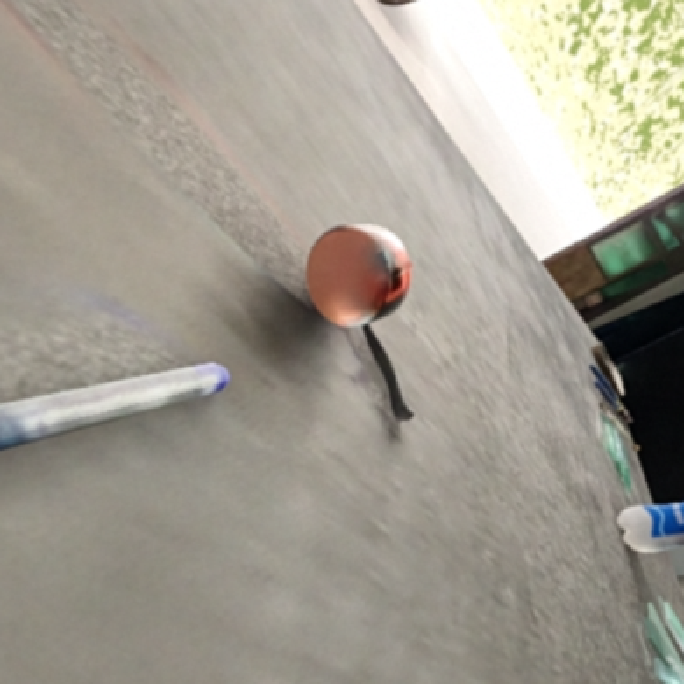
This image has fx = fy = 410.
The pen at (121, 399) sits 17cm from the camera.
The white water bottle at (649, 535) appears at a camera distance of 55cm.
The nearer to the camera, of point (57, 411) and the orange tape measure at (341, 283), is point (57, 411).
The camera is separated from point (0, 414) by 14cm.
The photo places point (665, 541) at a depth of 54cm.
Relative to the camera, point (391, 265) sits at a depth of 26cm.
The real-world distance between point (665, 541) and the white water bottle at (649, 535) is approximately 2cm.
